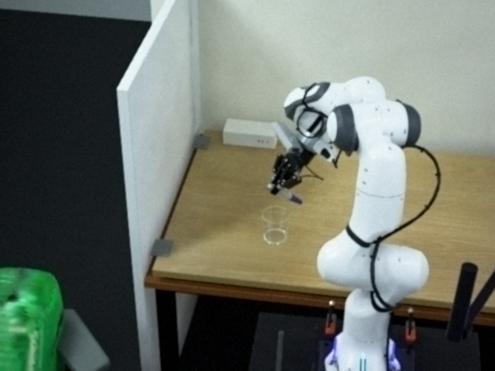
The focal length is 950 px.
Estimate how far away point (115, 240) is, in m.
3.96
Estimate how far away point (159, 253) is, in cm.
276.8
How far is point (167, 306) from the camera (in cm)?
283.4
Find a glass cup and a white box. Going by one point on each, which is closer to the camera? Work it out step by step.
Glass cup: pixel (272, 217), depth ≈ 285.8 cm
White box: pixel (249, 138), depth ≈ 322.8 cm
Depths: 285.8 < 322.8
Closer: glass cup
